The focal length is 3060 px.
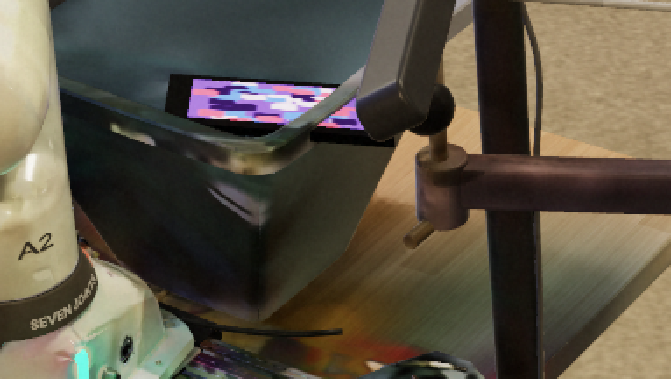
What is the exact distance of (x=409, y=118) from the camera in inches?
66.43

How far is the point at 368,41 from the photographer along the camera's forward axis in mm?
2556

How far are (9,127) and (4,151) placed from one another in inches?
0.81

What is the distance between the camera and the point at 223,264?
257.9 cm

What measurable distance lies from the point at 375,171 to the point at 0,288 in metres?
0.43

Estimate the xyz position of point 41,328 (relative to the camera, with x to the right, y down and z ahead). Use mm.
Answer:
(-230, 109, 2381)

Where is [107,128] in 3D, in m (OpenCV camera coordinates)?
(-0.185, -0.049, 2.478)

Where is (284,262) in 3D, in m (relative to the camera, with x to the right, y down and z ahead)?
(-0.043, 0.062, 2.589)

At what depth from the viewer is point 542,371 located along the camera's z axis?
8.074ft

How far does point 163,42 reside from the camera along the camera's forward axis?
2.58 meters

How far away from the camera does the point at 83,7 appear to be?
2.64m

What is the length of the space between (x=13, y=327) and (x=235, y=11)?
391mm

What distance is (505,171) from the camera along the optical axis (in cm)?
180.4

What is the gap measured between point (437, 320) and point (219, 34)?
0.31 metres

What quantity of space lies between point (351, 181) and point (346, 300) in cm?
11.4

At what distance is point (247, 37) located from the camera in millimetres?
2574

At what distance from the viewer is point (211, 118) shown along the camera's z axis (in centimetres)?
245.1
